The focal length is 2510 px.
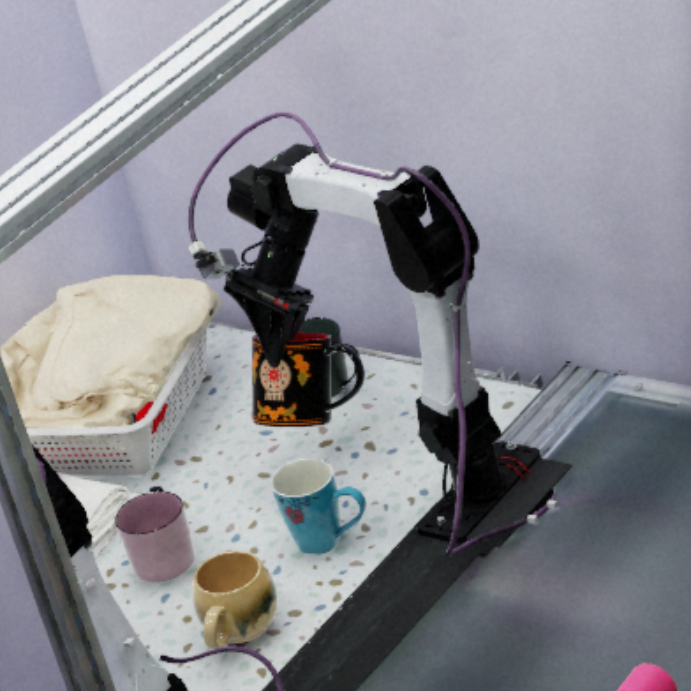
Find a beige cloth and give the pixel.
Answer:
(80, 358)

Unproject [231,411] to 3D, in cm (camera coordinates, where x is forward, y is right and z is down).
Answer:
(352.7, -16.0, 9.3)

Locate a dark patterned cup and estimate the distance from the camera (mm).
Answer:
(293, 381), 3224 mm

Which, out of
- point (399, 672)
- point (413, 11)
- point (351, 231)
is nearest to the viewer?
point (399, 672)

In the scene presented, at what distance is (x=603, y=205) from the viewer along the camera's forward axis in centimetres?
325.7

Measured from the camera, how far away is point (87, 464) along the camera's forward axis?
343.6 cm

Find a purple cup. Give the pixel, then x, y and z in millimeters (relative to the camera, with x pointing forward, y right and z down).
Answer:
(157, 536), at (3172, -237, 241)

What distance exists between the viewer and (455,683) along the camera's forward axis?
2.918 m

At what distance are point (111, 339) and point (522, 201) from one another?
60.8cm

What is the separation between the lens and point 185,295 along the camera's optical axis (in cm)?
352.9

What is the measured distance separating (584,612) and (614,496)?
22.9 cm

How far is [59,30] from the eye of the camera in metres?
3.599

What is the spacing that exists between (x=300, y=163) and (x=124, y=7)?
1.894 feet

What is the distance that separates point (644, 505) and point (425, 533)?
0.278 meters

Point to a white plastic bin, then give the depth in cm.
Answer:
(140, 453), 339.7 cm

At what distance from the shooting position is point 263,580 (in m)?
3.043

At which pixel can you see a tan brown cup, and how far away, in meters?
(233, 577), 3.117 meters

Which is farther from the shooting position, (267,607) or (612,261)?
(612,261)

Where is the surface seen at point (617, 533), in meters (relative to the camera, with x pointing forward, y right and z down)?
(3.091, 0.336, 0.232)

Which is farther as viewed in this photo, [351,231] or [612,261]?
[351,231]

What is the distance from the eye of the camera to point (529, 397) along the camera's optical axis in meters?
3.397

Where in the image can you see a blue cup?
(305, 519)

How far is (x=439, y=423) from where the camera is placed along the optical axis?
3151 mm
